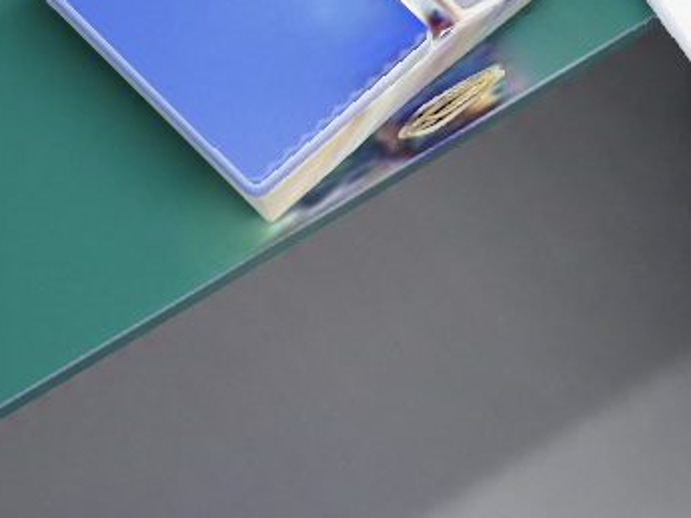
Is the surface at <567, 89> or is the tan rubber bands at <469, 89> the farther one from the camera?
a. the surface at <567, 89>
b. the tan rubber bands at <469, 89>

a

Is the surface at <77, 11> or is the surface at <515, 295> the farther one from the camera?
a. the surface at <77, 11>
b. the surface at <515, 295>

b

Is the surface at <71, 407> or is the surface at <383, 31> the farther one from the camera?
a. the surface at <383, 31>
b. the surface at <71, 407>

b

Is the surface at <655, 499> less than 8 metres away from where the picture was taken?
a. Yes
b. No

a

9.9 metres: is the surface at <163, 135> farther than that from the camera?
a. No
b. Yes

a

Work out how far the tan rubber bands at <469, 89> is from the surface at <655, 499>.
a. 0.2 metres
b. 0.4 metres
c. 0.8 metres
d. 1.6 metres

c

